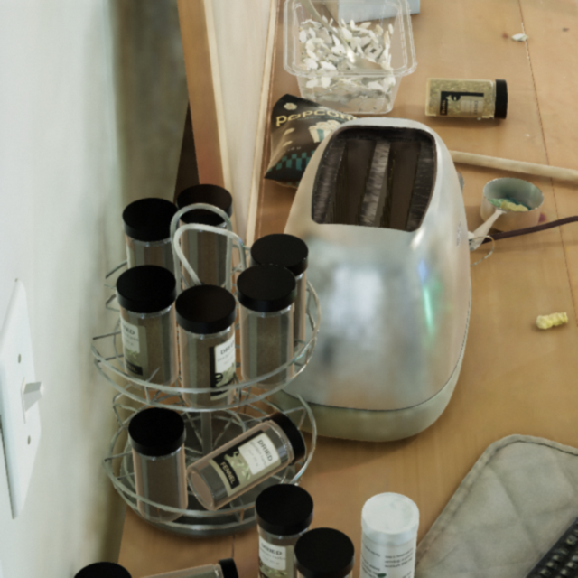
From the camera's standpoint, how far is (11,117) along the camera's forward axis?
802 mm

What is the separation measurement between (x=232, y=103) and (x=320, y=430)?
1.020 ft

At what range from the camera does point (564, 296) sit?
145.3 cm

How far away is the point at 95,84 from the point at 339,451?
38.6 centimetres

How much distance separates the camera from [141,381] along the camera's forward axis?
1.09 m

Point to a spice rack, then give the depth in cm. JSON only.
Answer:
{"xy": [220, 432], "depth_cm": 128.5}

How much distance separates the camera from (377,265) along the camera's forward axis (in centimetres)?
120.7

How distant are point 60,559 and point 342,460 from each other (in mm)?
329

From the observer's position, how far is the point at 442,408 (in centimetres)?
130.2

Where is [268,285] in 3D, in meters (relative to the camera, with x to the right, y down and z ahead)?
(-0.014, -0.002, 1.082)

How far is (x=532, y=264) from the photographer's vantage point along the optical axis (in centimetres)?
149.3

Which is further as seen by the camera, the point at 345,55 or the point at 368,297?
the point at 345,55

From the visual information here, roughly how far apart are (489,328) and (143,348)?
1.425 ft

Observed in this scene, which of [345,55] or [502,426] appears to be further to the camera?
[345,55]

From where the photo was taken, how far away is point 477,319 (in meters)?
1.43

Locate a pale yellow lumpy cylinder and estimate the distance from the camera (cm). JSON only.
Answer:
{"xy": [553, 321], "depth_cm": 141.4}

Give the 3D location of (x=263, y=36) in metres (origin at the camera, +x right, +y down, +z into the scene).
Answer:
(-0.029, -0.284, 1.717)

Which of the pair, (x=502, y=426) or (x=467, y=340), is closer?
(x=502, y=426)

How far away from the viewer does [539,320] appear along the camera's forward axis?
1.41 m
